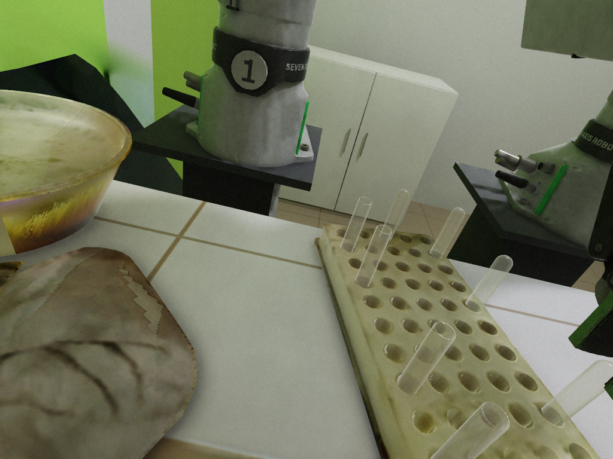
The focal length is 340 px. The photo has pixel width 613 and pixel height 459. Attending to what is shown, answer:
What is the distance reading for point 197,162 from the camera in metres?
0.437

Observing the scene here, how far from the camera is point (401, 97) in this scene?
5.969 ft

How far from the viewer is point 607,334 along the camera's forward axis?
18.0 cm

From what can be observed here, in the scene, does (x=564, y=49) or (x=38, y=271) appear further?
(x=38, y=271)

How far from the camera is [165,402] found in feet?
0.557

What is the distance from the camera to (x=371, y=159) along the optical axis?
6.640 feet

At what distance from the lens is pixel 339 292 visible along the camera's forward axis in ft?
0.873

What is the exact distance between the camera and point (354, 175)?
2089 mm

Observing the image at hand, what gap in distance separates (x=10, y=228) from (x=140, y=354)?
0.425ft

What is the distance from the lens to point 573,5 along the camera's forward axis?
10.7 cm

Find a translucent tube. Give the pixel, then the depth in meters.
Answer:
[568,406], 0.188 meters

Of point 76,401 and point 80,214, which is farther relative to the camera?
point 80,214

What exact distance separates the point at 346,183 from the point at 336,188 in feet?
0.251

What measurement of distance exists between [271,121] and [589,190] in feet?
1.389

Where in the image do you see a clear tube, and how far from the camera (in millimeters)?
(367, 262), 245 millimeters

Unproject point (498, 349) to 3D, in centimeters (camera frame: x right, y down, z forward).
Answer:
(13.7, 8.6, 24.2)

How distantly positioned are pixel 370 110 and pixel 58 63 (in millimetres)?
1501

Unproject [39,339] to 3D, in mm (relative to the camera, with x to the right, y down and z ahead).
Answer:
(-128, 53, 164)
